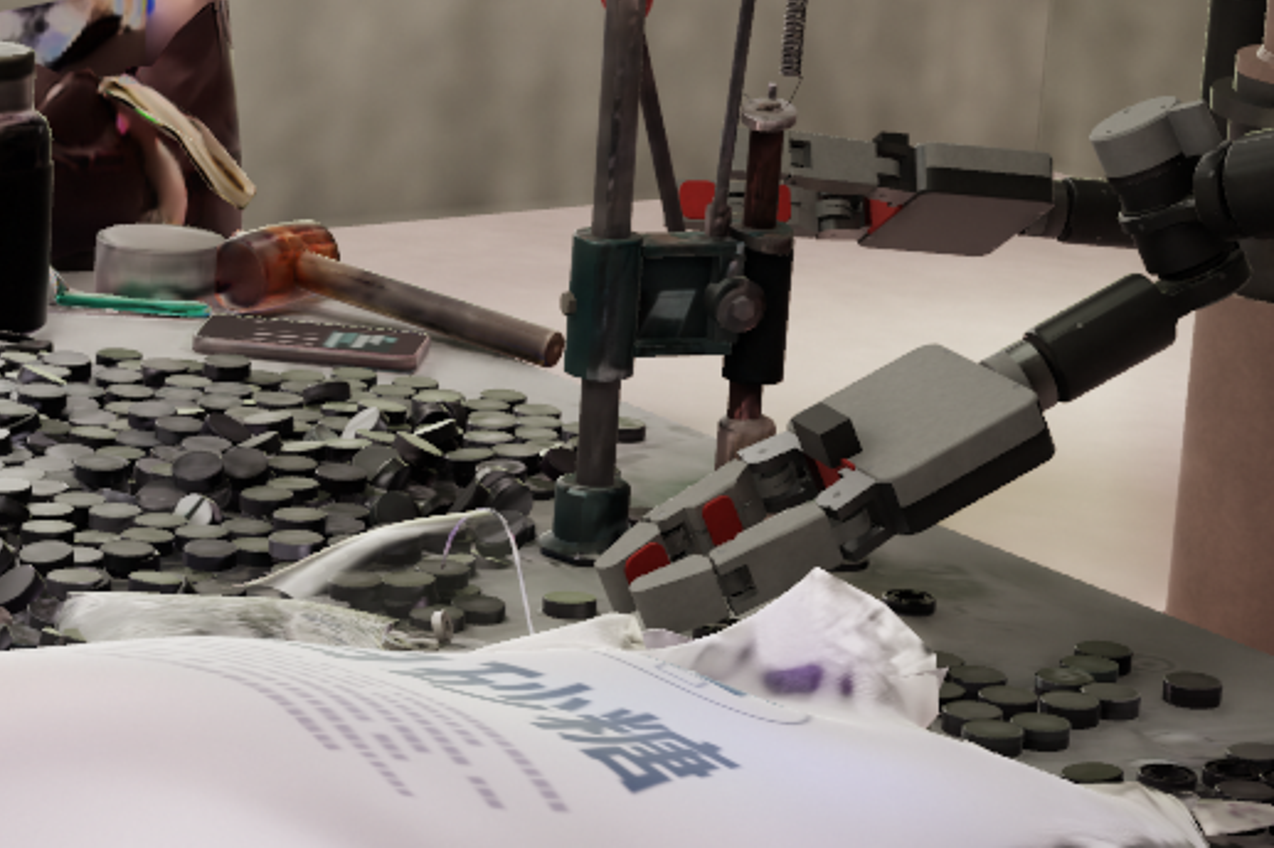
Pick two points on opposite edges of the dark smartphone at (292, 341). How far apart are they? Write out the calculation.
Real size ≈ 17.2 cm
Edge pixels: (194, 332), (428, 354)
Size in pixels = √((428 - 194)² + (354 - 332)²) = 235 px
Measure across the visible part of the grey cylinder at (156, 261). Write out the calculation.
Real size ≈ 9.2 cm
Edge pixels: (96, 253), (216, 270)
Size in pixels = √((216 - 96)² + (270 - 253)²) = 121 px
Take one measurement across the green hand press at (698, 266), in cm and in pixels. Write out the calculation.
Real size ≈ 14.4 cm
Edge pixels: (572, 255), (790, 274)
Size in pixels = √((790 - 572)² + (274 - 255)²) = 219 px
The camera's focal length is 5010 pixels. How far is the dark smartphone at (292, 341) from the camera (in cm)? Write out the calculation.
Depth = focal length · real size / size in pixels = 5010 · 17.2 / 235 = 366.7 cm
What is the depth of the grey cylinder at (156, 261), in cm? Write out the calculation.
Depth = focal length · real size / size in pixels = 5010 · 9.2 / 121 = 380.9 cm
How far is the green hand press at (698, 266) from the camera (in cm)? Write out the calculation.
Depth = focal length · real size / size in pixels = 5010 · 14.4 / 219 = 329.4 cm
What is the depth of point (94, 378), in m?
3.54
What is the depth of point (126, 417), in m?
3.40
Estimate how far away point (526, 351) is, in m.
3.70
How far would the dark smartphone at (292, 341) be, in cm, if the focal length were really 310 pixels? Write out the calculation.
Depth = focal length · real size / size in pixels = 310 · 17.2 / 235 = 22.7 cm
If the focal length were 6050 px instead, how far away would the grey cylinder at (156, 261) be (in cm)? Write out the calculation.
Depth = focal length · real size / size in pixels = 6050 · 9.2 / 121 = 460.0 cm
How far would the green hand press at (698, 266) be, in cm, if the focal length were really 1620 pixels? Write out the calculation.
Depth = focal length · real size / size in pixels = 1620 · 14.4 / 219 = 106.5 cm
